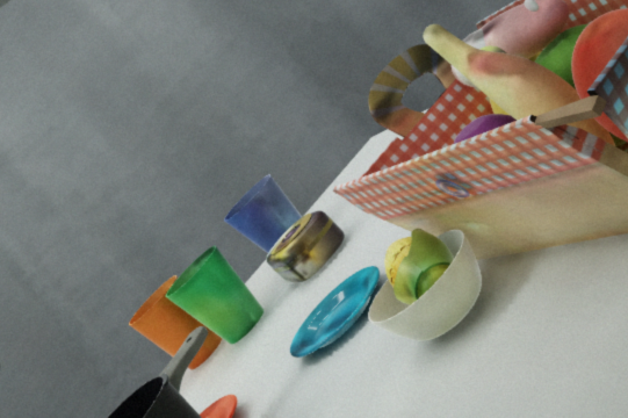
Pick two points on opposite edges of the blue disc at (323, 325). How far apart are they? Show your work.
Actual size: about 9.7 cm
Edge pixels: (293, 356), (379, 270)
Size in pixels = sqrt((379 - 293)^2 + (356 - 270)^2) = 122 px
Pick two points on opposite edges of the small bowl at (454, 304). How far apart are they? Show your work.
Actual size: about 7.1 cm
Edge pixels: (387, 331), (474, 256)
Size in pixels = sqrt((474 - 387)^2 + (331 - 256)^2) = 115 px
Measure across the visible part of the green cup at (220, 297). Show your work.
Actual size: about 6.1 cm
Edge pixels: (198, 320), (240, 278)
Size in pixels = sqrt((240 - 198)^2 + (320 - 278)^2) = 59 px
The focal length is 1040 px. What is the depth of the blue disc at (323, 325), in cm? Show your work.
Distance from the camera = focal length * actual size / size in pixels = 1040 * 9.7 / 122 = 82.7 cm
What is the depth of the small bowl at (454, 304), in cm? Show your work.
Distance from the camera = focal length * actual size / size in pixels = 1040 * 7.1 / 115 = 64.2 cm
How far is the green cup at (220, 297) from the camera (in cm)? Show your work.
Distance from the camera = focal length * actual size / size in pixels = 1040 * 6.1 / 59 = 107.5 cm
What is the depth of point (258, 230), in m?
1.147
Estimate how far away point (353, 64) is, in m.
1.734
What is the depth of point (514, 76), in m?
0.608
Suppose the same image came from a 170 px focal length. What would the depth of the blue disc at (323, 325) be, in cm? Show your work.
Distance from the camera = focal length * actual size / size in pixels = 170 * 9.7 / 122 = 13.5 cm
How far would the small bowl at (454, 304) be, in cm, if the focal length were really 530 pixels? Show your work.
Distance from the camera = focal length * actual size / size in pixels = 530 * 7.1 / 115 = 32.7 cm
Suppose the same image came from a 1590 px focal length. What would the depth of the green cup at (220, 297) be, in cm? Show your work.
Distance from the camera = focal length * actual size / size in pixels = 1590 * 6.1 / 59 = 164.4 cm
